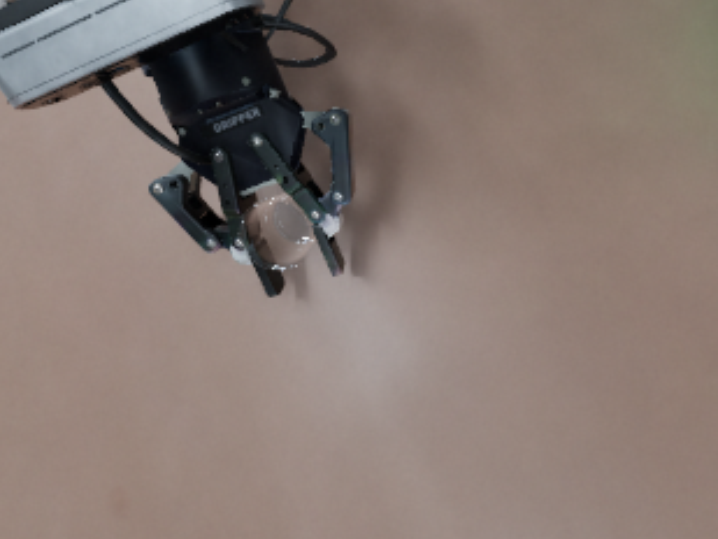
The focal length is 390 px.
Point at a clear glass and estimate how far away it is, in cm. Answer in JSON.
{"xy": [275, 221], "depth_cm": 28.0}
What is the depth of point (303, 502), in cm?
26.6
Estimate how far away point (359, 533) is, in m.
0.255
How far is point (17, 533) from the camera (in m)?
0.301
